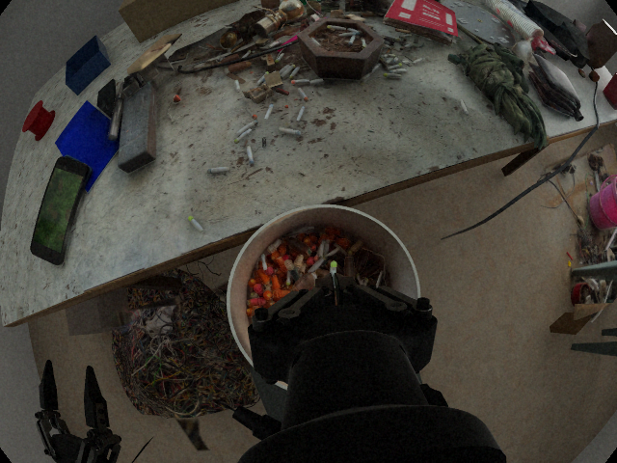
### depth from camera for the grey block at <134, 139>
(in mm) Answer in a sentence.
The image puts the grey block at <134, 139> at a depth of 288 mm.

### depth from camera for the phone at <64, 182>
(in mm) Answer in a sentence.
The image puts the phone at <64, 182> at a depth of 280 mm.

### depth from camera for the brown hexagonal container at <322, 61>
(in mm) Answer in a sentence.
The image puts the brown hexagonal container at <322, 61> at a depth of 284 mm.

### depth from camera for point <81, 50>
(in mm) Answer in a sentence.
The image puts point <81, 50> at a depth of 374 mm.

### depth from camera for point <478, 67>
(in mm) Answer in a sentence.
The image puts point <478, 67> at a depth of 290 mm.

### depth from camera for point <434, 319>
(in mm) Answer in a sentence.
The image puts point <434, 319> at a depth of 111 mm.

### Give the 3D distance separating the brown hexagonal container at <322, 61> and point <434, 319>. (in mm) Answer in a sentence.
The straight-line distance between the brown hexagonal container at <322, 61> and point <434, 319> is 316 mm.

